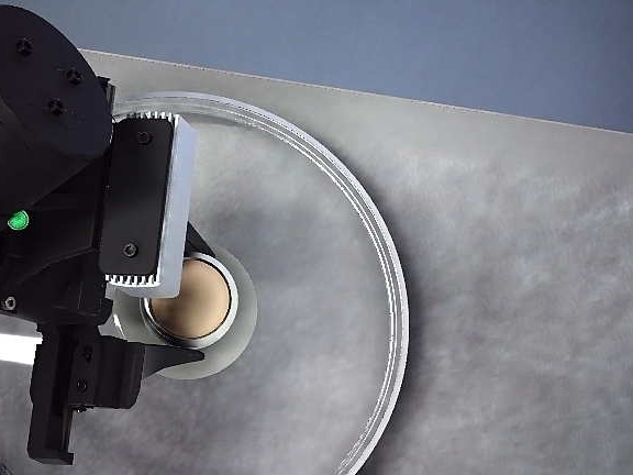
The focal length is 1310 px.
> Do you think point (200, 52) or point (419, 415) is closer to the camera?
Point (419, 415).
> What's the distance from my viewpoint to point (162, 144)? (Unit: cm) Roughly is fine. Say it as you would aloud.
Forty-eight centimetres.
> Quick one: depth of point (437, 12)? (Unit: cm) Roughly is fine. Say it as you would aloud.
One hundred fifty-five centimetres.
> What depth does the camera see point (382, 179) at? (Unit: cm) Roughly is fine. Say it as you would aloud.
Seventy-two centimetres.
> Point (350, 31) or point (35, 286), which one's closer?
Point (35, 286).
